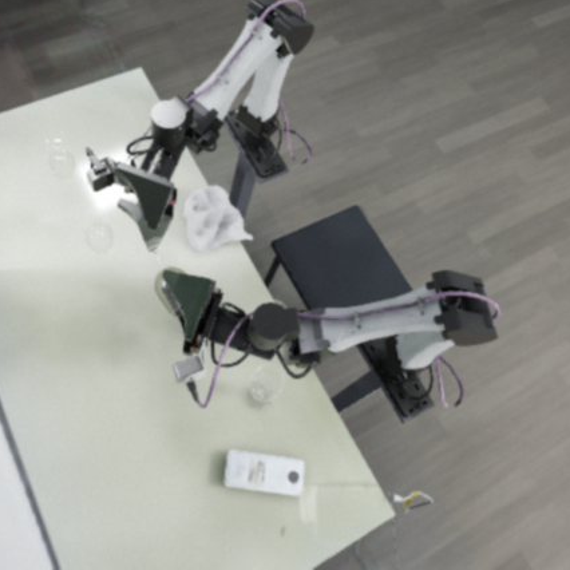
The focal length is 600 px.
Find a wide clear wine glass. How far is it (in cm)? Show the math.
Position in the image: (262, 384)
Opposite edges: (252, 374), (275, 397)
Size in the image = √((275 - 252)² + (397 - 374)²) = 33 px
True size ≈ 6.1 cm
Depth = focal length × true size / size in the image = 600 × 6.1 / 33 = 110.9 cm
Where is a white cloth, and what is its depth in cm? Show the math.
Position in the image: (222, 224)
Opposite edges: (206, 186), (221, 243)
Size in the image = √((221 - 206)² + (243 - 186)²) = 59 px
True size ≈ 13.1 cm
Depth = focal length × true size / size in the image = 600 × 13.1 / 59 = 133.2 cm
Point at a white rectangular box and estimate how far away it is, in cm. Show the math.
Position in the image: (256, 477)
Opposite edges: (226, 467), (303, 478)
Size in the image = √((303 - 226)² + (478 - 467)²) = 78 px
True size ≈ 14.8 cm
Depth = focal length × true size / size in the image = 600 × 14.8 / 78 = 113.8 cm
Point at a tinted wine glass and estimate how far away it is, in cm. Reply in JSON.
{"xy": [158, 282], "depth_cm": 96.7}
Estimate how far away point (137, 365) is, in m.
1.216
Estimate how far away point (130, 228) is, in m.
1.340
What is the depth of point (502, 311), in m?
2.192
